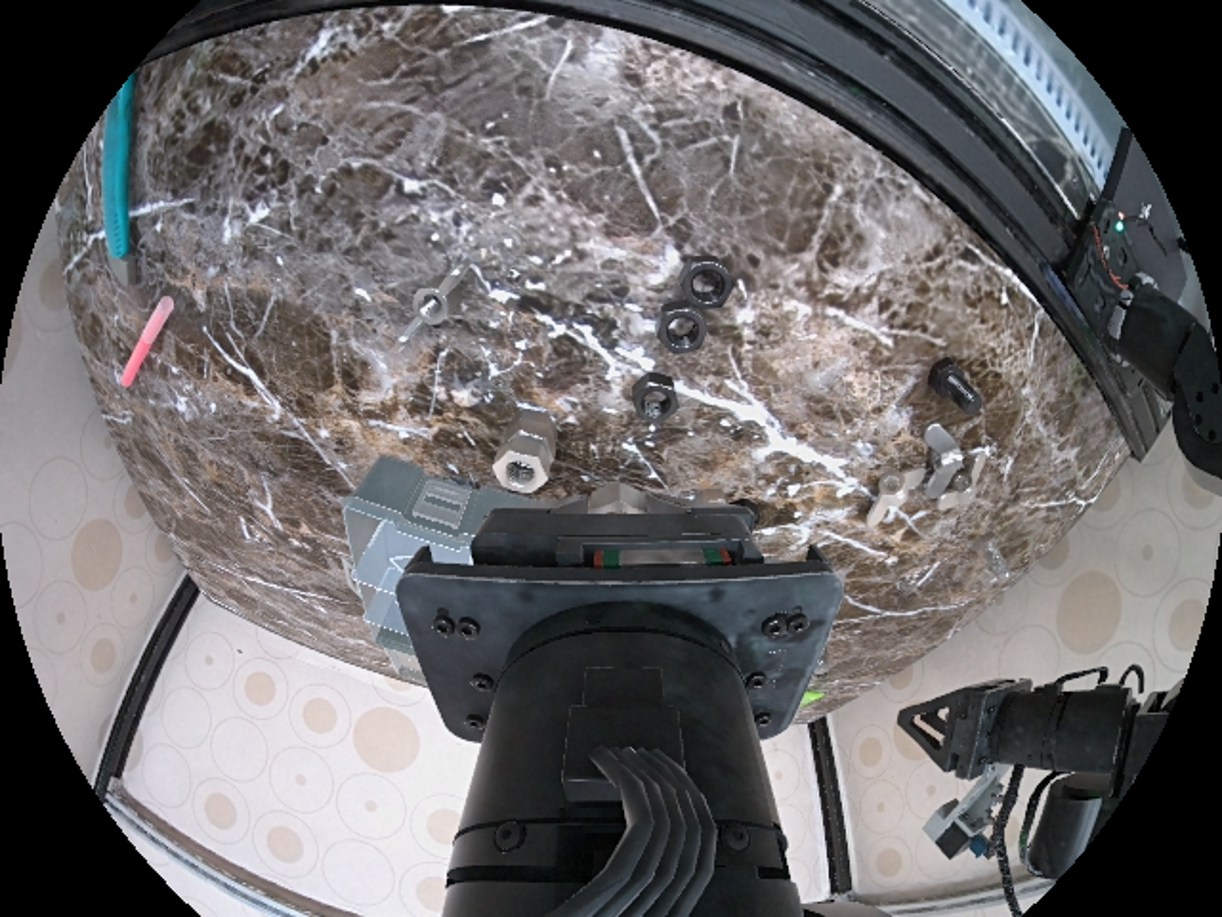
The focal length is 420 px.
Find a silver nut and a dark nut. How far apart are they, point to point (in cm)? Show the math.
Silver nut: at (512, 474), depth: about 20.2 cm
Dark nut: at (655, 409), depth: about 20.4 cm
Gap in the image plane: about 7.6 cm
Depth gap = 20.4 - 20.2 = 0.2 cm
Total distance = sqrt(gap in the image plane^2 + depth gap^2) = sqrt(7.6^2 + 0.2^2) = 7.6 cm
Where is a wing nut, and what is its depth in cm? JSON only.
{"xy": [438, 287], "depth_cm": 15.9}
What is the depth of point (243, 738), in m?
0.359
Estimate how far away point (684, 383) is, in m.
0.203
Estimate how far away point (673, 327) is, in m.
0.185
